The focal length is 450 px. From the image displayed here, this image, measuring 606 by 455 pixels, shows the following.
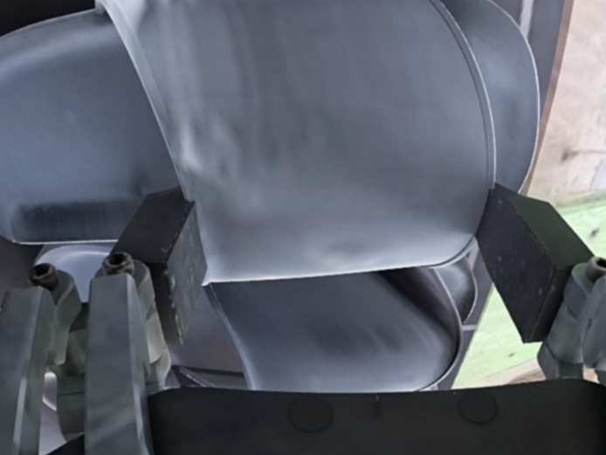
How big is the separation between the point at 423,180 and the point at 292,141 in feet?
0.106

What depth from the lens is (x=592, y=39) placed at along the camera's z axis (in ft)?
0.547

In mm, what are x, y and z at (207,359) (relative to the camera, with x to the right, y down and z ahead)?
(-54, 75, 246)

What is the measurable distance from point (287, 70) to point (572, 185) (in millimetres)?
199

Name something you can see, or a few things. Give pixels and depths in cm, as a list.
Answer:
- plain grey slide sandal [220,91]: 9.0 cm

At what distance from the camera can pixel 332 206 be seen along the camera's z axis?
10.1 cm

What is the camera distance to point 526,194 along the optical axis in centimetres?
21.3

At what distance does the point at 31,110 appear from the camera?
0.147 metres

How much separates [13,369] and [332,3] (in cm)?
9.7

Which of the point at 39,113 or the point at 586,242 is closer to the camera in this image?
the point at 39,113

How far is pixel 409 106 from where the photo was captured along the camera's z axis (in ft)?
0.314

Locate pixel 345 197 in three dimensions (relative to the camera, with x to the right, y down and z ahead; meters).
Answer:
(0.009, -0.007, 0.100)

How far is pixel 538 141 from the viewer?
19.8 cm

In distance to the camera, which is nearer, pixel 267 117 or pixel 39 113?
pixel 267 117

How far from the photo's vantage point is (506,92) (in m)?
0.143

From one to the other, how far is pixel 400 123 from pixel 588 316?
2.21 inches

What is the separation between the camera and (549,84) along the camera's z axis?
18.3 cm

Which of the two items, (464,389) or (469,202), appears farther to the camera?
(469,202)
